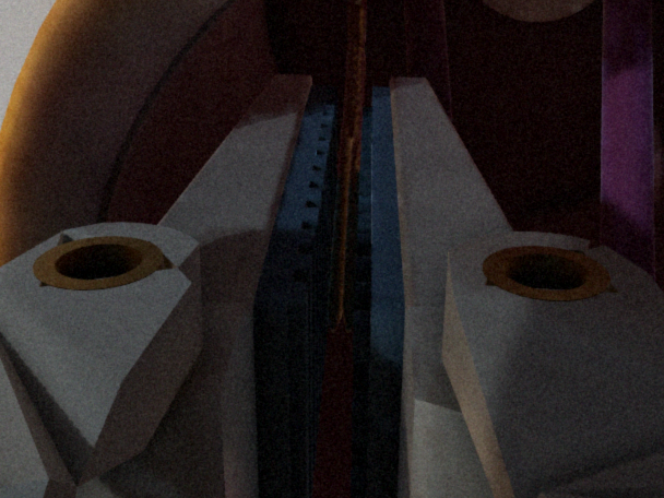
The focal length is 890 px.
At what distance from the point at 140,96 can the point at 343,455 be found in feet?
0.259

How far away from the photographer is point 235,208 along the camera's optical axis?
0.208 feet

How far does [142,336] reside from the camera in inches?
1.42

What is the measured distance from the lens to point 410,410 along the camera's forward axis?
4.4 centimetres

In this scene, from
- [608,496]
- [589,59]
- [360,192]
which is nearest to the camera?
[608,496]

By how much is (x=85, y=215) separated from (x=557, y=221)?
145mm

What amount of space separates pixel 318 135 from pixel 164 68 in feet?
0.062

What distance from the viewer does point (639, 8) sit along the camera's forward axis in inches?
5.30

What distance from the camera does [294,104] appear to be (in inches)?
3.52

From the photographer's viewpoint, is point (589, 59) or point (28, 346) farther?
point (589, 59)

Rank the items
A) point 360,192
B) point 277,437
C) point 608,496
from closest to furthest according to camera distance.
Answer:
point 608,496, point 277,437, point 360,192

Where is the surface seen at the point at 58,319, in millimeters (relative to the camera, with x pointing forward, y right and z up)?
(37, -11, -3)

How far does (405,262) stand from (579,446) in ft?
0.083

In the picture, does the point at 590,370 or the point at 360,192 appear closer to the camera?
the point at 590,370

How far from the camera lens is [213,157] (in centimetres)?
7.4

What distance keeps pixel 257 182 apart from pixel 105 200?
0.048ft

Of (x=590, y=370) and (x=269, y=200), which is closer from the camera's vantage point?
(x=590, y=370)

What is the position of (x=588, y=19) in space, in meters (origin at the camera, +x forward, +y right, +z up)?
(0.184, 0.054, 0.048)

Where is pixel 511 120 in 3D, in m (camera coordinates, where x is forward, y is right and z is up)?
(0.197, 0.040, 0.029)

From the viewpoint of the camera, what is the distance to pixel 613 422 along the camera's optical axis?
0.106ft

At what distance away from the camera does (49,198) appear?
0.074 meters

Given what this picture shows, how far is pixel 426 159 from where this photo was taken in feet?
0.242

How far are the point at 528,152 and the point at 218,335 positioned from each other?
165 millimetres
